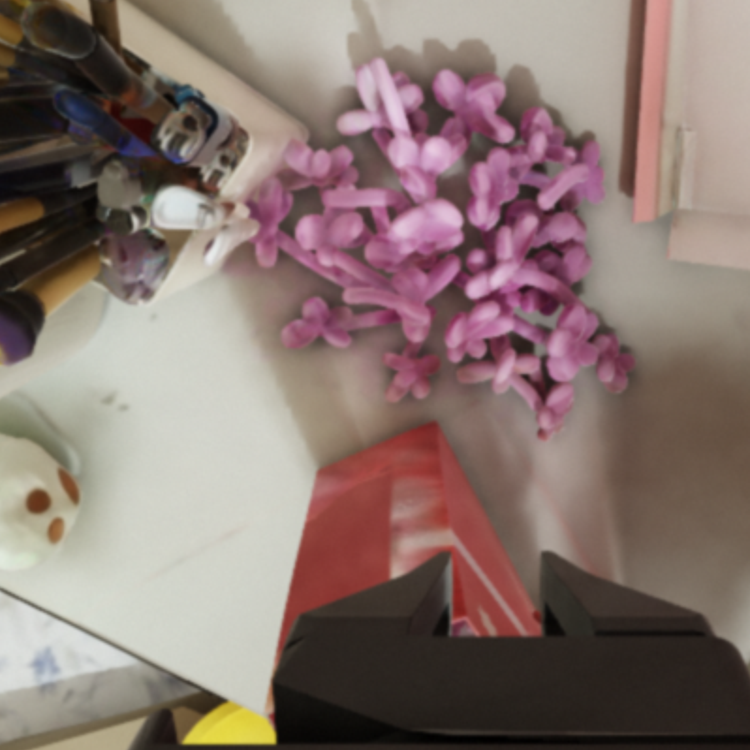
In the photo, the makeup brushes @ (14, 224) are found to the left of the gripper.
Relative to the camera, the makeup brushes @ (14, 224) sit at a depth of 30.4 cm.
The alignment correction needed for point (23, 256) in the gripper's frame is 17.3 cm to the left and 5.7 cm up.
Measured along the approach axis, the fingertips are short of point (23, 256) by 12.9 cm.
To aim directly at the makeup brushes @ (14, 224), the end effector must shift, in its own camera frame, up.
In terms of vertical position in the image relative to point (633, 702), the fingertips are further up.
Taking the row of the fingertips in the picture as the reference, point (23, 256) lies above it.
